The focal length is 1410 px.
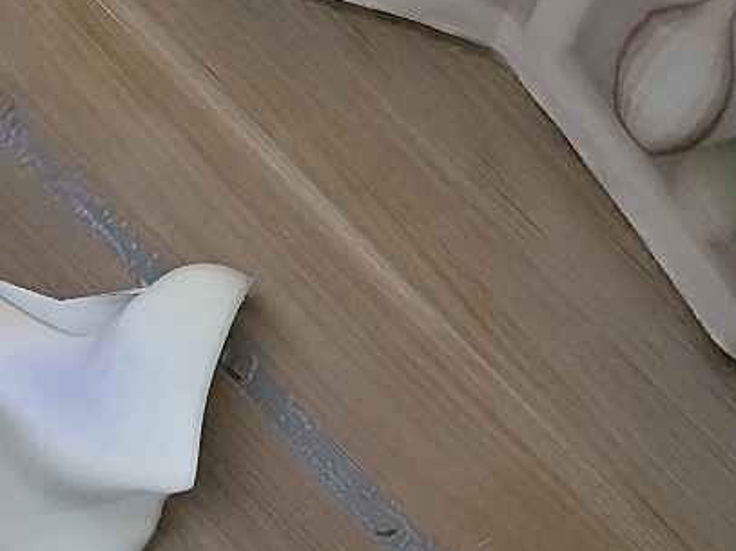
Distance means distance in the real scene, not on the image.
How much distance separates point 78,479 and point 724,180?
0.34 m

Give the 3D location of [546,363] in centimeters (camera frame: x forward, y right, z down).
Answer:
(76.1, 9.5, 4.7)

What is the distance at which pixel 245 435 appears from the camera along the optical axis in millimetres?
716

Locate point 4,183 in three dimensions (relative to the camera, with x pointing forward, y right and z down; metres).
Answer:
(0.744, -0.195, -0.049)

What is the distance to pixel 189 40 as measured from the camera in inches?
31.40

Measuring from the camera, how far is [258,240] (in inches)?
29.86

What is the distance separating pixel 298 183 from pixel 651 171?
0.19m

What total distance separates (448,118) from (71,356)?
283 millimetres

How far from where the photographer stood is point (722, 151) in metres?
0.69

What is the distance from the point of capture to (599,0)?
70.6 cm

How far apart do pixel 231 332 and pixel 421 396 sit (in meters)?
0.10

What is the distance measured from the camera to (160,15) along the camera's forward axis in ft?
2.63

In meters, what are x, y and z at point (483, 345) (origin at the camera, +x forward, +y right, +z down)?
(0.759, 0.061, 0.037)

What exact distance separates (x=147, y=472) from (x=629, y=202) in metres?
0.30

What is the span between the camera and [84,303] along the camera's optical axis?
2.151 feet

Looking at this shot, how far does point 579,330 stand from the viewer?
77.2 cm

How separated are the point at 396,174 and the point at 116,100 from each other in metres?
0.16

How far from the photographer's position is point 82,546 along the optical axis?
665mm
